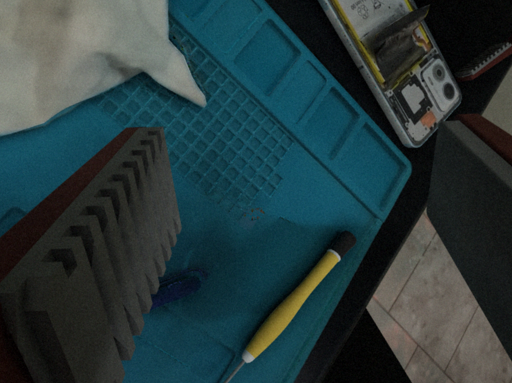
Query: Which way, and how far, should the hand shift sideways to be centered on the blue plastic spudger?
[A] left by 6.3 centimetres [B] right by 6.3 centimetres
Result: A
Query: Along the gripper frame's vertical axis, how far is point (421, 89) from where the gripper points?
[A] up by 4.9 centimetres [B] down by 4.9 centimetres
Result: B
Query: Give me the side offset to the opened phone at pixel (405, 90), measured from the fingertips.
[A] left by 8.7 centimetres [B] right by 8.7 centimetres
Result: B
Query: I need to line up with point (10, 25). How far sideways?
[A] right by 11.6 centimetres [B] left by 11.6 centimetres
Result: B
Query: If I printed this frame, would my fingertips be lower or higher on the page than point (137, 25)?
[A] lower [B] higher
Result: A
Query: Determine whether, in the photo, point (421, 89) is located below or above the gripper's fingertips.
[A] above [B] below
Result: A
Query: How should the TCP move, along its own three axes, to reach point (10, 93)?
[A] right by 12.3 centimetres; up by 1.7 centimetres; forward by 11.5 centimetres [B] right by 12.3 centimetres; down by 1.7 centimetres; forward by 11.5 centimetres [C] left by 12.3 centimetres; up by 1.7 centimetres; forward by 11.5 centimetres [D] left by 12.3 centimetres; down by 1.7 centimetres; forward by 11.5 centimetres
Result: D
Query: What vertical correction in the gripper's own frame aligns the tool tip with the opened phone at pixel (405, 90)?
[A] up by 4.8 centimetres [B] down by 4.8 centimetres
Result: B
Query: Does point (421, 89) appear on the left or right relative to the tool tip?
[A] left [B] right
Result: B
